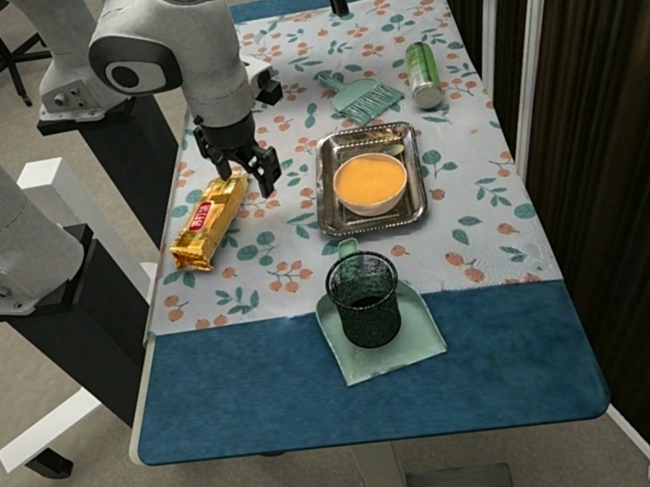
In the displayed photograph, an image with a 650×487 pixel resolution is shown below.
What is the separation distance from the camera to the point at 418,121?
1.05 m

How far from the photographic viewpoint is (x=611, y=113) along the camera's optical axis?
33.75 inches

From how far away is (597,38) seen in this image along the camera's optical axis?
0.81m

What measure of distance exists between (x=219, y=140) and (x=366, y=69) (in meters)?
0.53

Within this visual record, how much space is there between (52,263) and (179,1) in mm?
496

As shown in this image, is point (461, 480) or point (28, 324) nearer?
point (28, 324)

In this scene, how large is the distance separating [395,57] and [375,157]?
37.2 centimetres

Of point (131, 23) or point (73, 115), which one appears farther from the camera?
point (73, 115)

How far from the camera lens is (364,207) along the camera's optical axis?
2.834 ft

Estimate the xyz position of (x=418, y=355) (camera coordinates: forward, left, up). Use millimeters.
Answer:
(746, -124, -148)

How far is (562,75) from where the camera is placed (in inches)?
36.17

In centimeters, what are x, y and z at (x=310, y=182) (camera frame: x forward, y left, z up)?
(100.0, 2.5, 10.8)

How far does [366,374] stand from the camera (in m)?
0.74

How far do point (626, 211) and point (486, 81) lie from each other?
80.7 centimetres

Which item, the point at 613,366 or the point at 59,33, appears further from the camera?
the point at 613,366

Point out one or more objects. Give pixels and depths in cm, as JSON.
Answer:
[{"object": "green dustpan", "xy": [409, 346], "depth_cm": 75.6}, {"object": "green brush", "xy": [354, 96], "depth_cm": 111.6}, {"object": "green drink can", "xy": [428, 76], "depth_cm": 103.8}, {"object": "gold biscuit package", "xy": [217, 194], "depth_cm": 96.7}, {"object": "black mesh pen holder", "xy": [378, 331], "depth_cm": 74.0}]

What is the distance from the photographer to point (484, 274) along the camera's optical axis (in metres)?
0.81

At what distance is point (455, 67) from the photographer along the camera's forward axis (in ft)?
3.71
